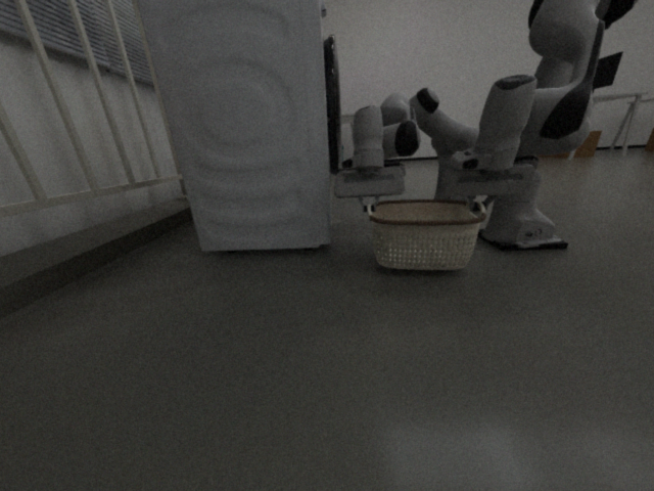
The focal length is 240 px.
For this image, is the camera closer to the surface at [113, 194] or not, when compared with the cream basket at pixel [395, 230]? no
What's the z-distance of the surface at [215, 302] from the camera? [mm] 618
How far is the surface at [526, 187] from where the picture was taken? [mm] 609
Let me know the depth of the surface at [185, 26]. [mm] 639
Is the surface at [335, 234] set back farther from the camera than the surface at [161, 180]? no
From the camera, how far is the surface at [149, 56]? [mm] 1295
